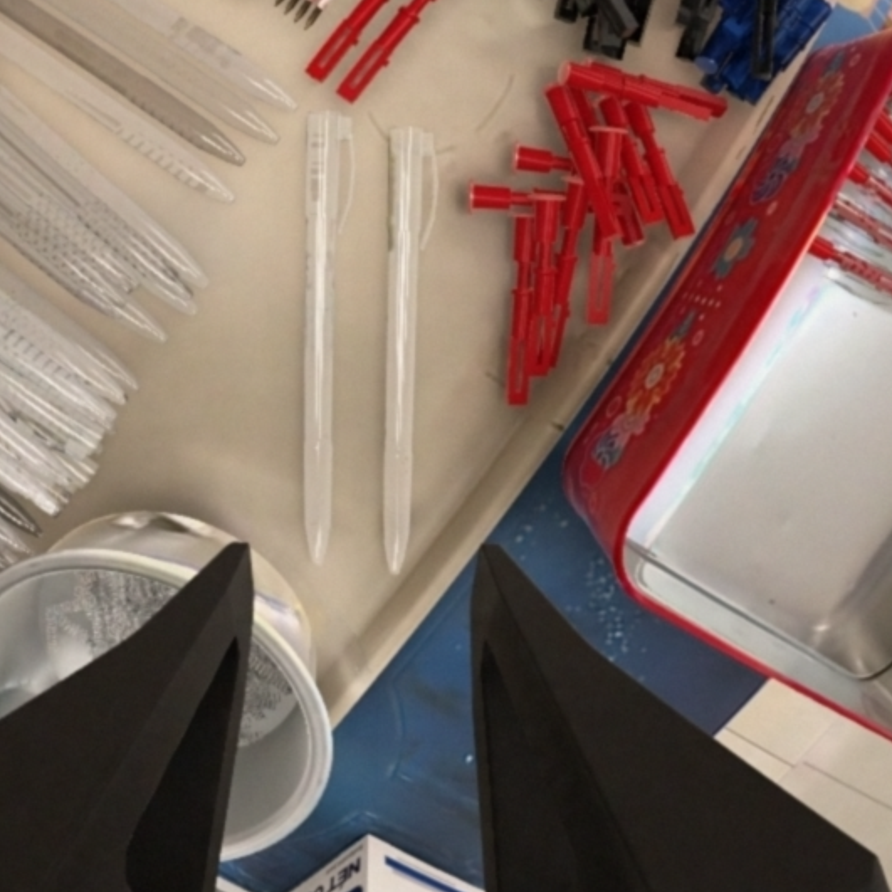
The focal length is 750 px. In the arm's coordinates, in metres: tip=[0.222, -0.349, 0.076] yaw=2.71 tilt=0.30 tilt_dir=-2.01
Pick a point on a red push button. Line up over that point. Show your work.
Red push button: at (545, 241)
Where the gripper would land: (372, 395)
Offset right in the picture ≈ 0.047 m
Offset up in the picture ≈ 0.050 m
Picture right, in the arm's axes = (cos(yaw), sin(yaw)) = (cos(2.71), sin(2.71)) = (-0.908, 0.418)
Picture up, in the arm's axes = (-sin(yaw), cos(yaw)) = (-0.418, -0.908)
Move = offset right · picture right + offset up · picture up = 0.047 · (-0.908, 0.418) + 0.050 · (-0.418, -0.908) = (-0.064, -0.026) m
New position = tip + move = (0.222, -0.349) + (-0.064, -0.026) = (0.158, -0.375) m
Distance to move = √((-0.064)² + (-0.026)²) = 0.069 m
Lined up before the move (within 0.02 m)? 0.069 ≥ 0.02, so no
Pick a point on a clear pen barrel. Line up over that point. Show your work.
Clear pen barrel: at (46, 340)
Where the gripper would land: (372, 395)
Offset right in the picture ≈ -0.097 m
Offset up in the picture ≈ 0.017 m
Picture right, in the arm's axes = (cos(yaw), sin(yaw)) = (cos(2.71), sin(2.71)) = (-0.908, 0.418)
Picture up, in the arm's axes = (-sin(yaw), cos(yaw)) = (-0.418, -0.908)
Move = offset right · picture right + offset up · picture up = -0.097 · (-0.908, 0.418) + 0.017 · (-0.418, -0.908) = (0.081, -0.056) m
New position = tip + move = (0.222, -0.349) + (0.081, -0.056) = (0.303, -0.405) m
Distance to move = √(0.081² + (-0.056)²) = 0.098 m
Lined up before the move (within 0.02 m)? 0.098 ≥ 0.02, so no
